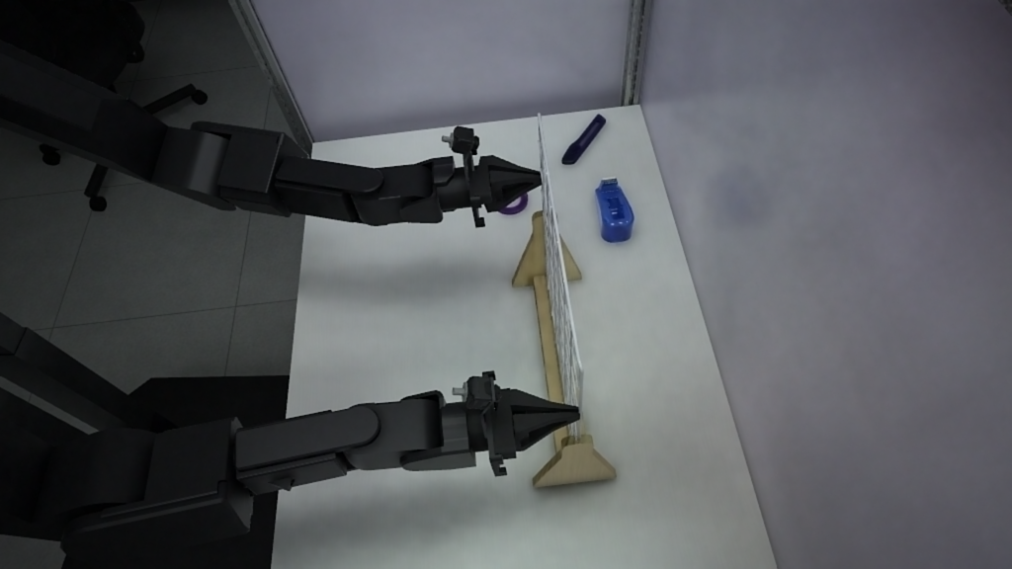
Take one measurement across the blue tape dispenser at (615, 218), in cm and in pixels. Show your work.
Real span ≈ 12.4 cm
Edges: (609, 177), (619, 241)
Span in the image = √((619 - 609)² + (241 - 177)²) = 65 px
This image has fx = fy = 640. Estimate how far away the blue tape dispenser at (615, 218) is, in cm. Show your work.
Distance = focal length × real span / span in the image = 640 × 12.4 / 65 = 122.1 cm
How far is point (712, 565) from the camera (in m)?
0.869
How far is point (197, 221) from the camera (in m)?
2.269
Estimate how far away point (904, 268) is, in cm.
50.9
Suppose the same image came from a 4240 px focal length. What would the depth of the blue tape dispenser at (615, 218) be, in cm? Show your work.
Distance = focal length × real span / span in the image = 4240 × 12.4 / 65 = 808.9 cm
